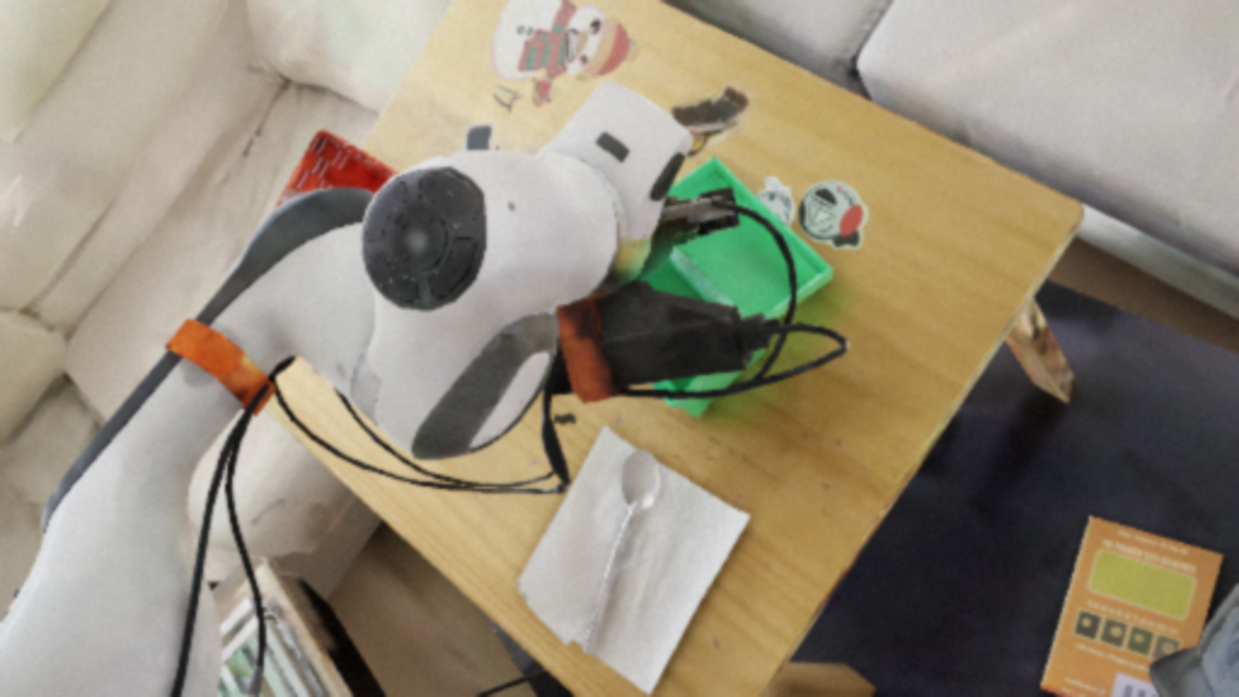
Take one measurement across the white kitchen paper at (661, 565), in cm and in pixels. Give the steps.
Physical size ≈ 15.0 cm
Edge pixels: (607, 662), (703, 491)
Apparent size = sqrt((703 - 607)^2 + (662 - 491)^2) = 196 px
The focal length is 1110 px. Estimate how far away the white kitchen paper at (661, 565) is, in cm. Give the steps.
Distance = focal length * physical size / apparent size = 1110 * 15.0 / 196 = 84.9 cm
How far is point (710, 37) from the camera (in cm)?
93.1
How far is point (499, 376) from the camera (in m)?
0.581
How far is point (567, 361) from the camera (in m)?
0.696
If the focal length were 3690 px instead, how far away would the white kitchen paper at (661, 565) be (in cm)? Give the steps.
Distance = focal length * physical size / apparent size = 3690 * 15.0 / 196 = 282.4 cm
